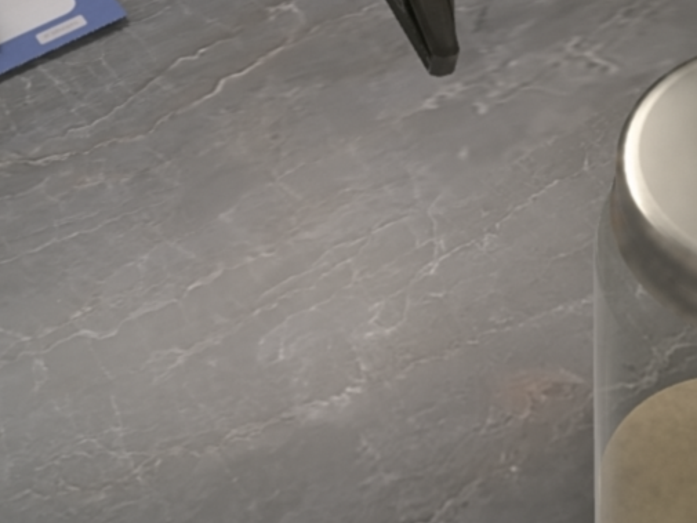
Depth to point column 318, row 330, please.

Approx. 0.371 m.

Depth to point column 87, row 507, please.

Approx. 0.345 m.

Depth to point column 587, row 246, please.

Approx. 0.376 m.

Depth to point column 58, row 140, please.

Approx. 0.443 m.

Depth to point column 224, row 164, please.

Approx. 0.422 m.

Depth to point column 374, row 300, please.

Approx. 0.375 m.

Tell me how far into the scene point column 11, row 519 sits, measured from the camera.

Approx. 0.346 m.

